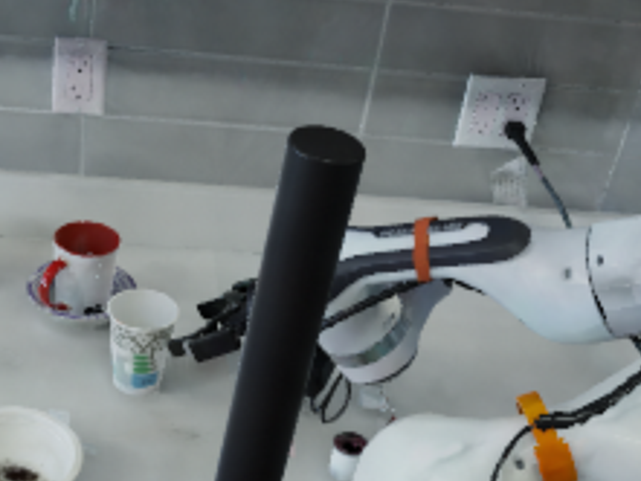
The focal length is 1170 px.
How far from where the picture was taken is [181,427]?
142.3 cm

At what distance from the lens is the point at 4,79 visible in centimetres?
160.0

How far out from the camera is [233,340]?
1.310 m

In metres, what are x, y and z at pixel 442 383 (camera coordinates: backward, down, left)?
(-1.593, 0.195, -0.165)

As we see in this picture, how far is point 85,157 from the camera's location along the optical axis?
5.519 feet

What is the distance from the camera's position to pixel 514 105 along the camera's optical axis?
5.689 feet

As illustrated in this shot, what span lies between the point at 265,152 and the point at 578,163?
0.484 metres

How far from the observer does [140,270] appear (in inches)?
66.96

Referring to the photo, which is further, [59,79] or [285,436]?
[59,79]

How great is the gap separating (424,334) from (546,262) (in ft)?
2.047

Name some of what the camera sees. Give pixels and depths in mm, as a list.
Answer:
- paper cup (131, 308): 1467 mm
- white bowl (1, 447): 1316 mm

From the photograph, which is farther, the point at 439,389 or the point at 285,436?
the point at 439,389

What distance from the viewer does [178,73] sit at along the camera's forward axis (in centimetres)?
163.5

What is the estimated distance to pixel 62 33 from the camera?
1577 mm

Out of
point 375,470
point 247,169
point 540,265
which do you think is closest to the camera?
point 375,470

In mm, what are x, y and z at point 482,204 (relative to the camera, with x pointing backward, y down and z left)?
(-1828, -56, -250)

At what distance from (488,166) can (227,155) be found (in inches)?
15.71

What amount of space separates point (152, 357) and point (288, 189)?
105.1 centimetres
